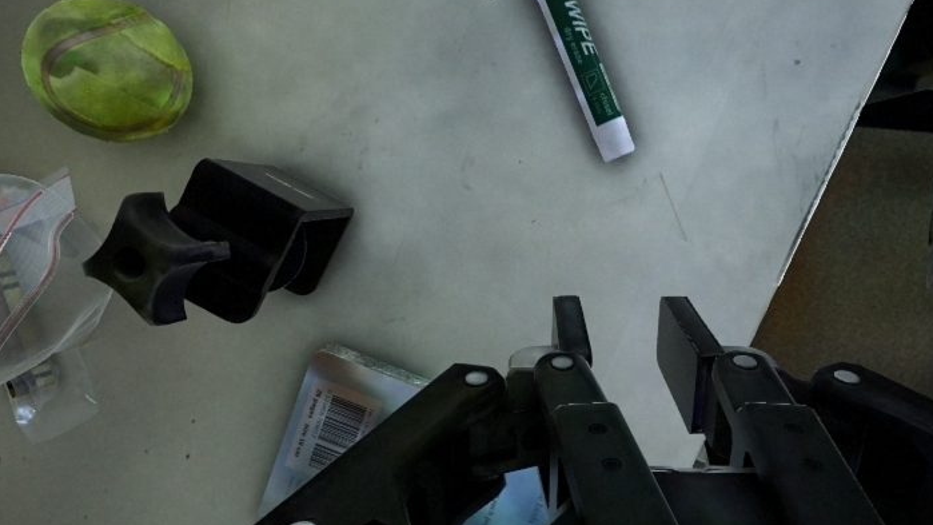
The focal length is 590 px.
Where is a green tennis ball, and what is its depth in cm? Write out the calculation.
Pixel: (86, 74)
Edge pixels: (68, 127), (145, 10)
Apparent size = √((145 − 68)² + (127 − 10)²) = 140 px
True size ≈ 6.1 cm
Distance = focal length × true size ÷ apparent size = 590 × 6.1 ÷ 140 = 25.7 cm
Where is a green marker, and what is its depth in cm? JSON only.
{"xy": [609, 123], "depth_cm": 27.3}
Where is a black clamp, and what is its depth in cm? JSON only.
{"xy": [239, 238], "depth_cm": 23.2}
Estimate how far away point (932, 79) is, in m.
0.708
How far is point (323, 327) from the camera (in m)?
0.309
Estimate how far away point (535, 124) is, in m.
0.291
